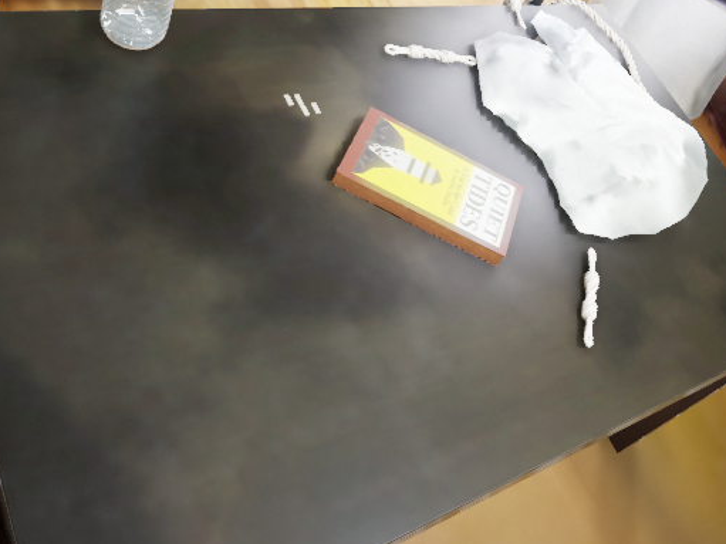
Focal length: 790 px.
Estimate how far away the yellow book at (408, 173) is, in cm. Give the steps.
Real span ≈ 18.8 cm
Opposite edges: (351, 144), (512, 228)
Span in the image = √((512 - 351)² + (228 - 144)²) = 182 px
Depth = focal length × real span / span in the image = 790 × 18.8 / 182 = 81.6 cm
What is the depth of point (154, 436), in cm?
56.9
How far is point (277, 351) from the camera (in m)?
0.650
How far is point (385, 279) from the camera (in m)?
0.742
